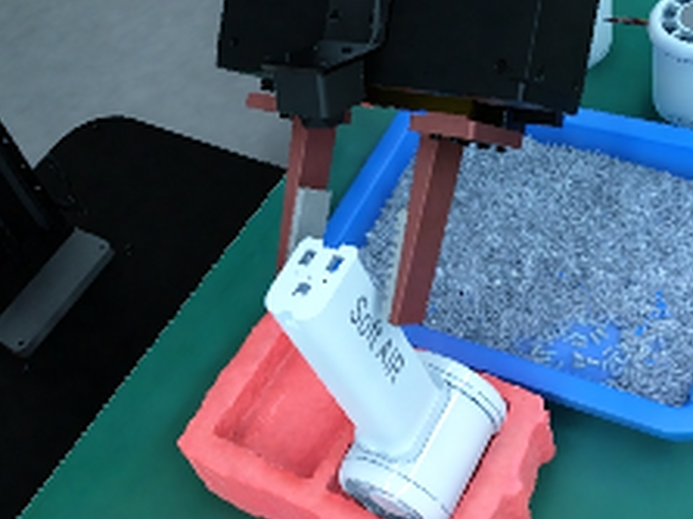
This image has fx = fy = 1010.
distance from camera to the blue screw tray at pixel x=685, y=144: 54.1 cm
point x=473, y=240 camera range: 55.2 cm
the blue screw tray at pixel x=685, y=144 to point x=430, y=383 straight line: 21.7 cm
point x=368, y=138 z distance from camera: 63.4 cm
depth reading for point x=20, y=430: 108.5 cm
point x=430, y=383 range from camera: 42.2 cm
